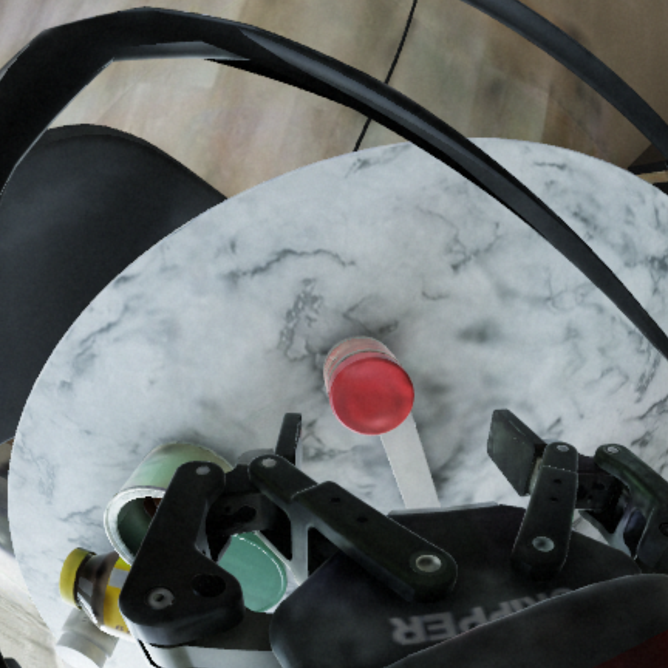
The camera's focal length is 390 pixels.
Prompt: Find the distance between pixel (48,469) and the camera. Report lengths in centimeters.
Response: About 25.7 cm.

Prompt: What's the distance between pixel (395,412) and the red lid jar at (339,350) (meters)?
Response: Estimated: 0.050 m.

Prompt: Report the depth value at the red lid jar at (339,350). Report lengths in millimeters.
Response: I'd estimate 226 mm.

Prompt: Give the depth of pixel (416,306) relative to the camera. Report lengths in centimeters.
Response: Close to 24.3 cm.

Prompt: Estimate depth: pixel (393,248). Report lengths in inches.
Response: It's about 9.2 in away.

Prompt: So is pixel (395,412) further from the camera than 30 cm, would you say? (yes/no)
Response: no

